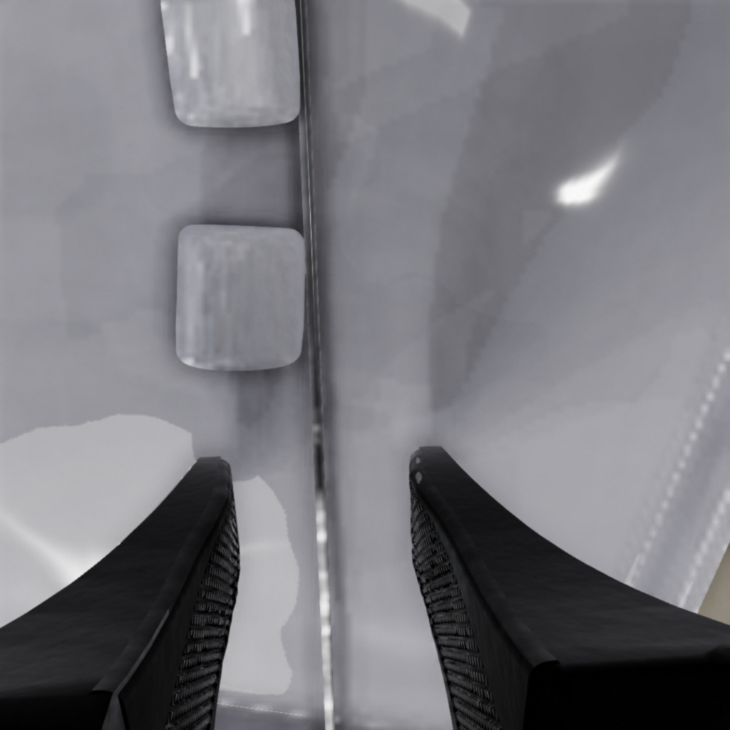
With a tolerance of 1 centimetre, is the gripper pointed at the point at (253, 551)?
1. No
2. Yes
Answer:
1. No
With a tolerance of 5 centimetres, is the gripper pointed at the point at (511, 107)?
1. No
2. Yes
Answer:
1. No
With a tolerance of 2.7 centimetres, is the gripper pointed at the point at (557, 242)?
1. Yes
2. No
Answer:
2. No
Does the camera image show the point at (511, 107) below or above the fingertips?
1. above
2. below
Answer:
1. above
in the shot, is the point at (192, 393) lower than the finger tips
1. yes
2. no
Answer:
2. no
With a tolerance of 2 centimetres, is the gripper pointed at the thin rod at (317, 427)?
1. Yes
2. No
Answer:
1. Yes
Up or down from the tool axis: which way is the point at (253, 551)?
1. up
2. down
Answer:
2. down
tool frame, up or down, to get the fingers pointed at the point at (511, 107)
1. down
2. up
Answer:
2. up
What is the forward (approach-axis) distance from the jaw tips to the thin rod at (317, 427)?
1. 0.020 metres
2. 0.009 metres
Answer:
2. 0.009 metres
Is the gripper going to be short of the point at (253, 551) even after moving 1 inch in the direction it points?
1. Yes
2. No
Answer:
2. No
